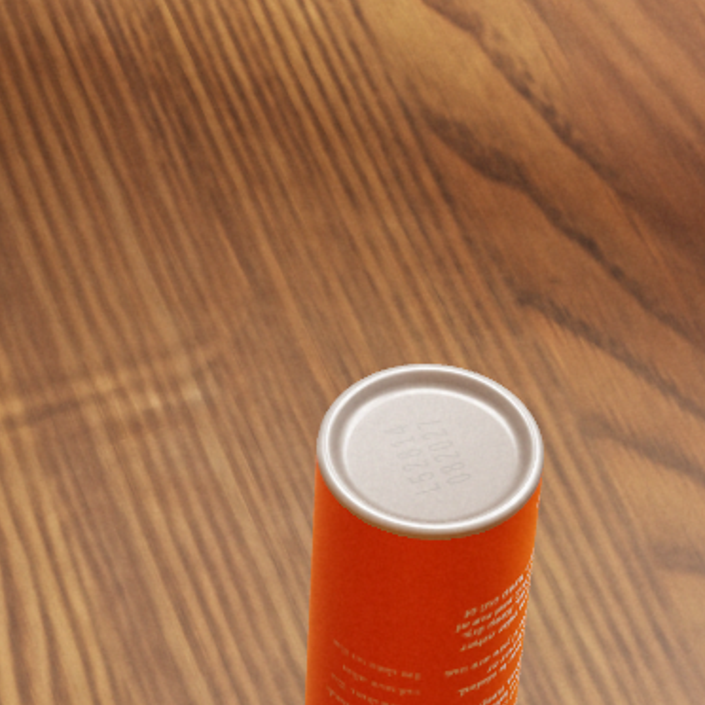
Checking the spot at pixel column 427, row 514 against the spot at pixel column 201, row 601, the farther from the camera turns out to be the spot at pixel column 201, row 601.
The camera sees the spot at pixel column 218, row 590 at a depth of 0.611 meters.
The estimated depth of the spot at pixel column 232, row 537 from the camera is 0.619 meters.
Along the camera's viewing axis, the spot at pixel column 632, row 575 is 0.617 meters out.
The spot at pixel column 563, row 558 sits 0.619 meters from the camera.
